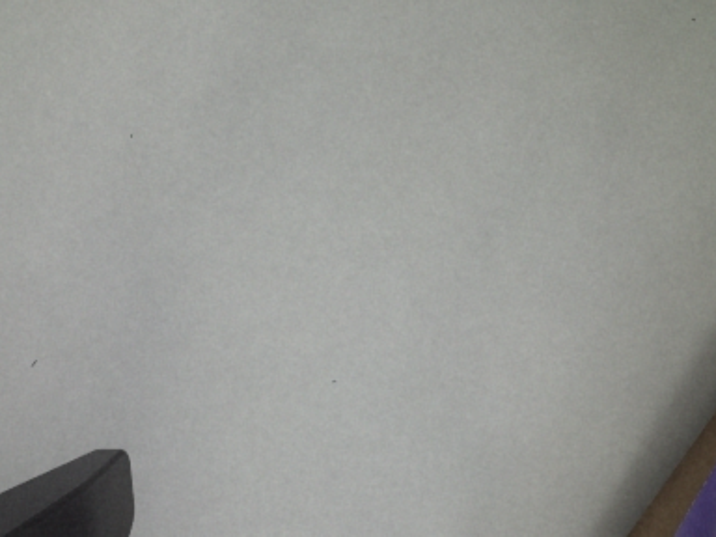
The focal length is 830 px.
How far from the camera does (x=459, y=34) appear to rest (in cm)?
27.0

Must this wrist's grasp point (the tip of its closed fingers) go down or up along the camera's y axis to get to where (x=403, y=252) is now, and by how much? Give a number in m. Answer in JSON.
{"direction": "up", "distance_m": 0.034}

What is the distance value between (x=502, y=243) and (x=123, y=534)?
19.1cm

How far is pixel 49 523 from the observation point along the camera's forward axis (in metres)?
0.086

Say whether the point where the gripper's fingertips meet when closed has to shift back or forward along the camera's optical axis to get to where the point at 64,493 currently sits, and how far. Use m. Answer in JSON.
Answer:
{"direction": "back", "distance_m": 0.019}

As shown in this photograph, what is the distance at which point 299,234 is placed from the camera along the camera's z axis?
278 mm

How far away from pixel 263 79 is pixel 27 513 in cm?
20.9

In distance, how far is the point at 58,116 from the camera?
0.277 metres

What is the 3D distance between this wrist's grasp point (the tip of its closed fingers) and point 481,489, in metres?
0.182

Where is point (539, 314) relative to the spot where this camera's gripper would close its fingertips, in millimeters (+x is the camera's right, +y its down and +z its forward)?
(47, -14, 168)

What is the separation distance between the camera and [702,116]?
0.885 feet

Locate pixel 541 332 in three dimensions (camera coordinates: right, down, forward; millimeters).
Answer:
(61, 22, 278)

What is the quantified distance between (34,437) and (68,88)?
120mm

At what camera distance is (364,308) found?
0.916 ft

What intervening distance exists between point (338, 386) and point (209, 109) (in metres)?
0.103

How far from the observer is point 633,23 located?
0.268 m

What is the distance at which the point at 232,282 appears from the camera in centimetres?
28.0

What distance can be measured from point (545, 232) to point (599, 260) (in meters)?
0.020

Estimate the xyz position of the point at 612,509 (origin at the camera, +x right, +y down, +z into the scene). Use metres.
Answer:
(0.086, 0.082, 0.282)

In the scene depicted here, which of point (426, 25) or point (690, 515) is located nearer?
point (690, 515)

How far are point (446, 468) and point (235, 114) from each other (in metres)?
0.139

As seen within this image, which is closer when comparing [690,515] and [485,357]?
[690,515]

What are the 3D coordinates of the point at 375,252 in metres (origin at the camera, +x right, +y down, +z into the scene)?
(0.006, -0.005, 0.277)

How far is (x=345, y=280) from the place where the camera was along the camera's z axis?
0.279 metres
